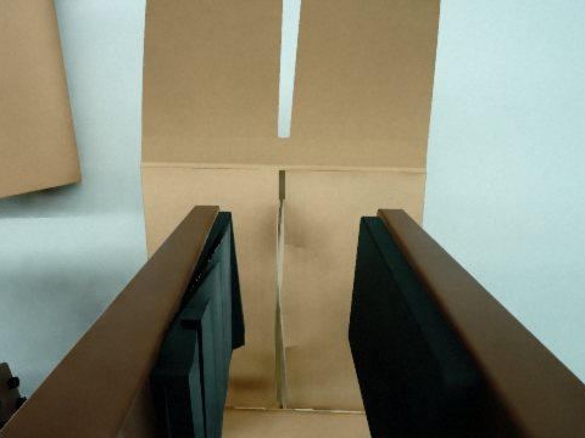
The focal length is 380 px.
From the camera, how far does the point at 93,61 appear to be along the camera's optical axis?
191 mm

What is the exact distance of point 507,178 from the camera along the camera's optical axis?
21.0 centimetres

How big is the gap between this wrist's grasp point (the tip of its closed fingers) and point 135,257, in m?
0.173

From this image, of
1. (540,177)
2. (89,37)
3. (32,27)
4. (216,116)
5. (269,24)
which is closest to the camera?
(269,24)

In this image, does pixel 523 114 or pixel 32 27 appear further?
pixel 523 114

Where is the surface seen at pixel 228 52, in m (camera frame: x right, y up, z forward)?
(-0.016, 0.041, 0.093)

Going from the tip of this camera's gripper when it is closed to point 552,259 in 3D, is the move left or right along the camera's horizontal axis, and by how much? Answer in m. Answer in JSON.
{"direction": "right", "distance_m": 0.144}

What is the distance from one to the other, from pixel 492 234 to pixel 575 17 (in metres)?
0.113

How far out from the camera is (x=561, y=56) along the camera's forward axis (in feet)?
0.648

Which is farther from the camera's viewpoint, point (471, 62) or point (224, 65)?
point (471, 62)

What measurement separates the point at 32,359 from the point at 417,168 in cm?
24.9

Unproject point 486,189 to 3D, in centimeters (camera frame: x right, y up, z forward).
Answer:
(10.4, 1.6, 21.1)

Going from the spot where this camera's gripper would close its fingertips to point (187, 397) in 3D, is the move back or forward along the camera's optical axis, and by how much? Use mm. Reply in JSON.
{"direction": "back", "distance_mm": 37}

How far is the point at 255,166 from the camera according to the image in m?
0.124

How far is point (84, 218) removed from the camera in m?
0.208

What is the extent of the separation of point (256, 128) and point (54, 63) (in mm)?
136

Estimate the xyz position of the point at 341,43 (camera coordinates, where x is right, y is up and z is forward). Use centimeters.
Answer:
(1.2, 4.2, 9.2)

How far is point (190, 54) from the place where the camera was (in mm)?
93

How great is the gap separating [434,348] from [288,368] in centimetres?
11.8

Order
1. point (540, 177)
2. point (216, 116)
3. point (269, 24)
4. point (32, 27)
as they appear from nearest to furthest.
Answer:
1. point (269, 24)
2. point (216, 116)
3. point (32, 27)
4. point (540, 177)

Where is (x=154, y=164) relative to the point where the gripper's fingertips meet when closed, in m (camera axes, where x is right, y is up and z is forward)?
(-0.046, 0.029, 0.055)

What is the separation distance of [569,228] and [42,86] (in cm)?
28.1

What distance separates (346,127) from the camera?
11.5 cm

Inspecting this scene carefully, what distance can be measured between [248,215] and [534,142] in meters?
0.167

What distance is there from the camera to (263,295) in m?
0.134

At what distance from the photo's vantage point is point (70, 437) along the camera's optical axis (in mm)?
23
